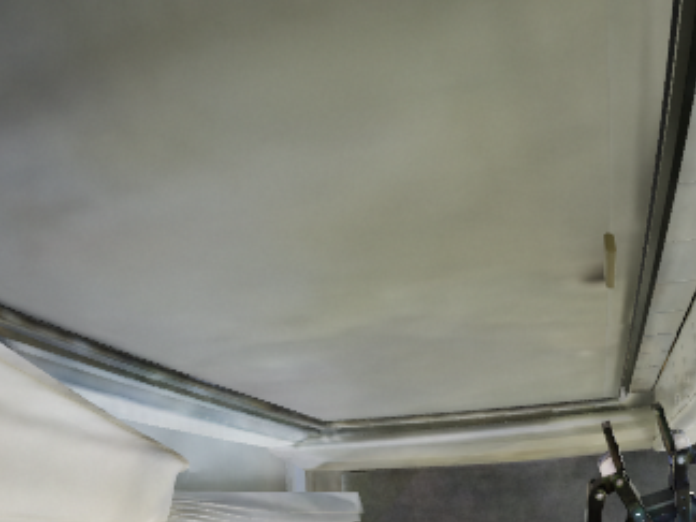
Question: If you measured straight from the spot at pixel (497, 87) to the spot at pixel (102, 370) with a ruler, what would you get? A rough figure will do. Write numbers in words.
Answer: sixty-four centimetres

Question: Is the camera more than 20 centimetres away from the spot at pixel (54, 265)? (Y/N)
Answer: Y

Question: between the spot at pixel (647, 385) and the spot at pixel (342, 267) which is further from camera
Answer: the spot at pixel (647, 385)

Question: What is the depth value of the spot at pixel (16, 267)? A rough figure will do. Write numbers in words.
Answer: fifty-three centimetres

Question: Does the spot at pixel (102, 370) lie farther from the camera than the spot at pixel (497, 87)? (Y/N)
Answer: Y

